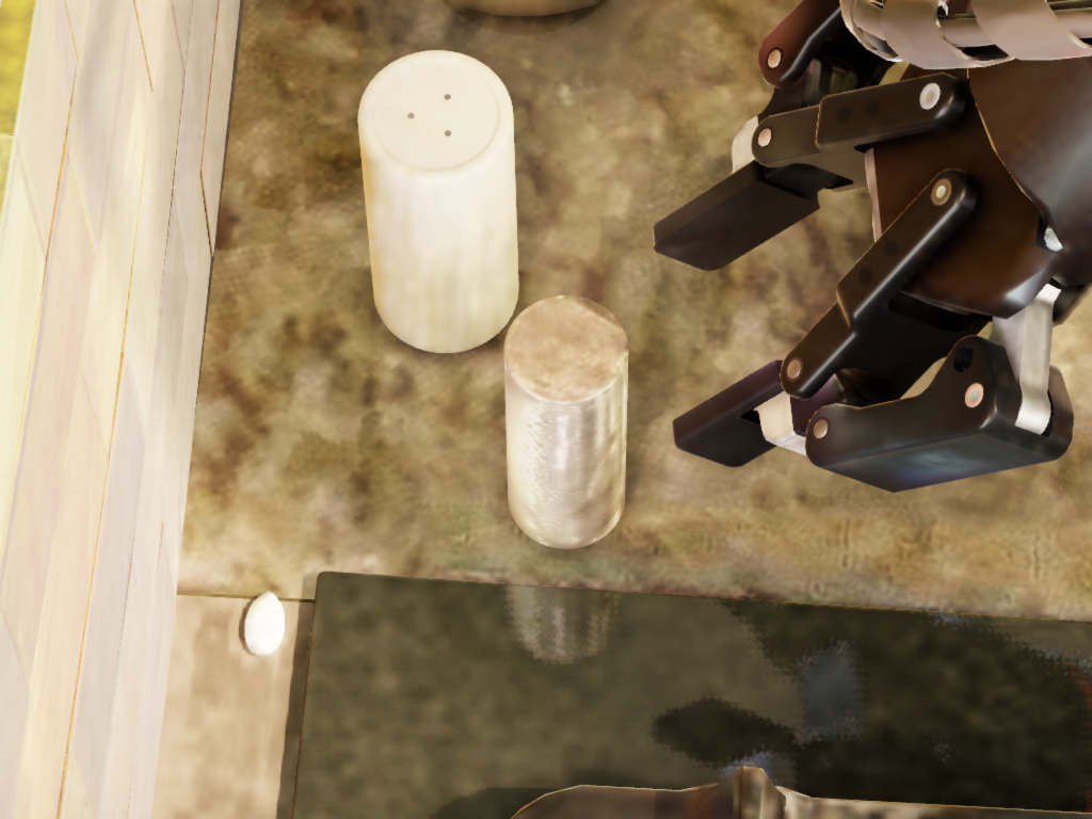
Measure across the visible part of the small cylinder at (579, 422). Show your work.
Real span ≈ 3.0 cm
Opposite edges: (505, 422), (626, 422)
Span in the image = 626 - 505 = 121 px
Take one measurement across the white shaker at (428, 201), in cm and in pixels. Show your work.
Real span ≈ 3.7 cm
Opposite edges: (365, 204), (515, 199)
Span in the image = √((515 - 365)² + (204 - 199)²) = 150 px
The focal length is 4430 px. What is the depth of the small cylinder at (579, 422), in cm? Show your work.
Depth = focal length × real span / span in the image = 4430 × 3.0 / 121 = 109.8 cm
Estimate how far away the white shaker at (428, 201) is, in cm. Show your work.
Depth = focal length × real span / span in the image = 4430 × 3.7 / 150 = 109.3 cm
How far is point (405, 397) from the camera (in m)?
1.14
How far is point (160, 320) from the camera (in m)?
1.05
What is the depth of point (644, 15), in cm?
119.5
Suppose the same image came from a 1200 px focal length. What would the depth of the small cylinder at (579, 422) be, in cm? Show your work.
Depth = focal length × real span / span in the image = 1200 × 3.0 / 121 = 29.8 cm
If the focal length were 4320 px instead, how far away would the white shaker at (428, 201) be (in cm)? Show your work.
Depth = focal length × real span / span in the image = 4320 × 3.7 / 150 = 106.6 cm
